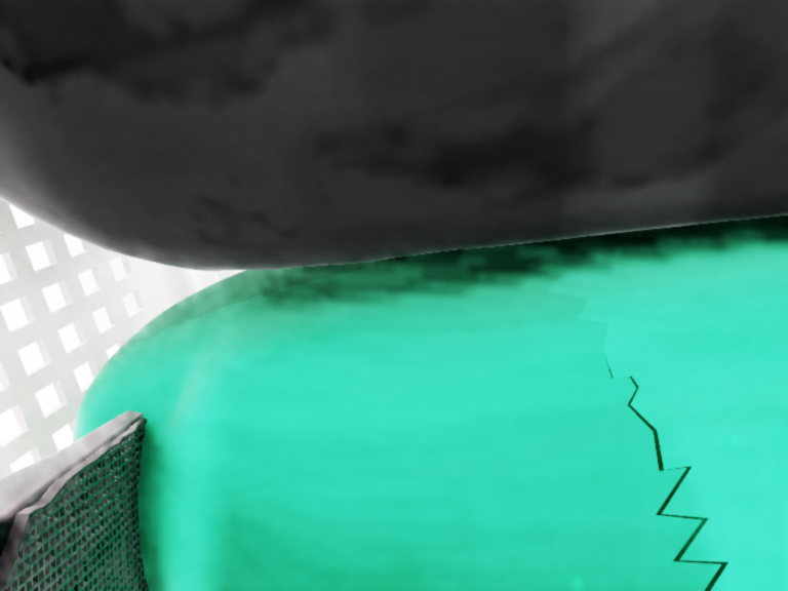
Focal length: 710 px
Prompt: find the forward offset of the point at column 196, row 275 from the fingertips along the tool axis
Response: around 6.8 centimeters

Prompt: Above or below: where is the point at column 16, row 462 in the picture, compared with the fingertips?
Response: below

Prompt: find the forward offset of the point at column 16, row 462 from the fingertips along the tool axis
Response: around 3.6 centimeters

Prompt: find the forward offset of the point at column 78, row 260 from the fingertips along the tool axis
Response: around 4.5 centimeters

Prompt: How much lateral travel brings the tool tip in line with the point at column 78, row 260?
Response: left by 7.7 centimeters

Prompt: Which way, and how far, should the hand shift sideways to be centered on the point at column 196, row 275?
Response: left by 5.7 centimeters

